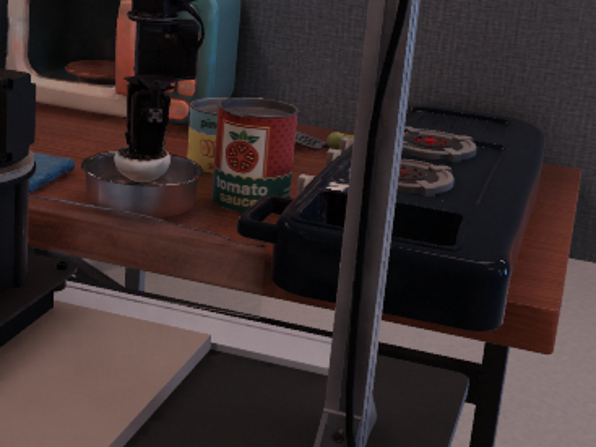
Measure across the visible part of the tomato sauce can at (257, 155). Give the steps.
True span ≈ 6.4 cm
Opposite edges: (214, 152), (293, 158)
Apparent span = √((293 − 214)² + (158 − 152)²) = 79 px
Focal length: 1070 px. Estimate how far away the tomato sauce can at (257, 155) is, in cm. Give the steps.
Depth = focal length × true span / apparent span = 1070 × 6.4 / 79 = 86.7 cm
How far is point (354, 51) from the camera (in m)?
1.147
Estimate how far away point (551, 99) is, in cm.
109.5
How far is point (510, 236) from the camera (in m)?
0.741
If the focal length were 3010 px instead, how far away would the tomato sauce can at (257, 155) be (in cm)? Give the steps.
Depth = focal length × true span / apparent span = 3010 × 6.4 / 79 = 243.8 cm
